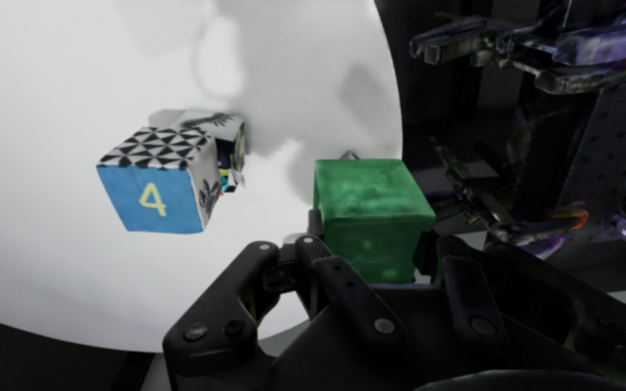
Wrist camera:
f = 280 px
depth of the plush block near (149, 165) (mm)	237
depth of point (323, 68) (mm)	343
depth of point (181, 48) (mm)	328
depth of point (24, 150) (mm)	399
depth of point (343, 328) (mm)	79
